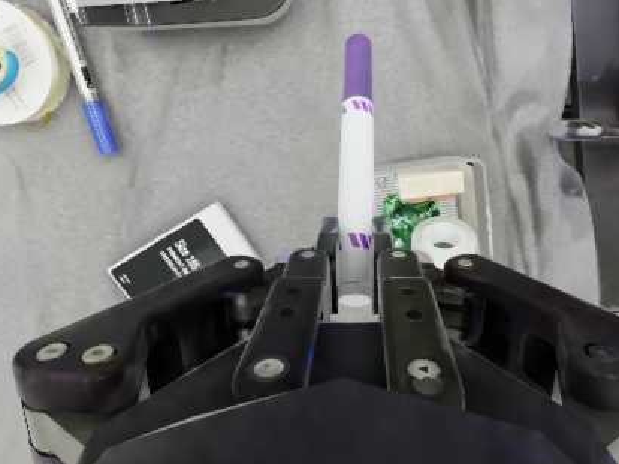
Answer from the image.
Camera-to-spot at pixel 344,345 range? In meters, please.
0.094
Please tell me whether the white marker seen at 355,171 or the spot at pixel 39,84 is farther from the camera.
spot at pixel 39,84
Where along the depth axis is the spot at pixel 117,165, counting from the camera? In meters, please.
0.424
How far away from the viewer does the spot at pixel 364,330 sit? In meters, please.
0.099
